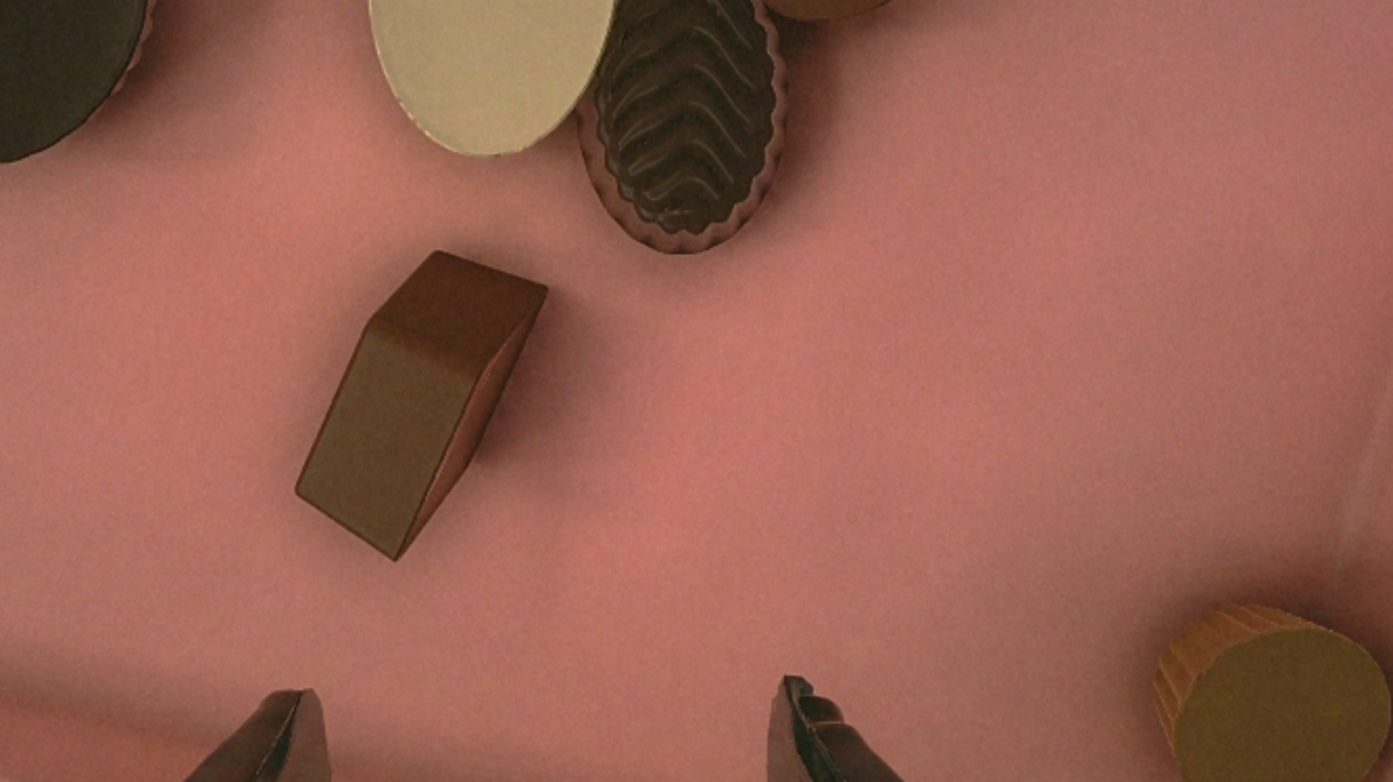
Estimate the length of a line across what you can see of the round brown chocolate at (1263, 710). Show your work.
Physical span ≈ 2.6 cm
Edge pixels: (1172, 747), (1378, 666)
Span in pixels = √((1378 − 1172)² + (747 − 666)²) = 221 px
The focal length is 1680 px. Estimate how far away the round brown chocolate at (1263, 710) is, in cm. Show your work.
Distance = focal length × physical span ÷ span in pixels = 1680 × 2.6 ÷ 221 = 19.8 cm
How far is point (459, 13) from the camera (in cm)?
19.4
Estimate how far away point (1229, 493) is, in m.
0.217
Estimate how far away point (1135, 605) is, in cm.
21.9
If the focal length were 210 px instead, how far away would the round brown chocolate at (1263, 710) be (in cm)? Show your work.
Distance = focal length × physical span ÷ span in pixels = 210 × 2.6 ÷ 221 = 2.5 cm
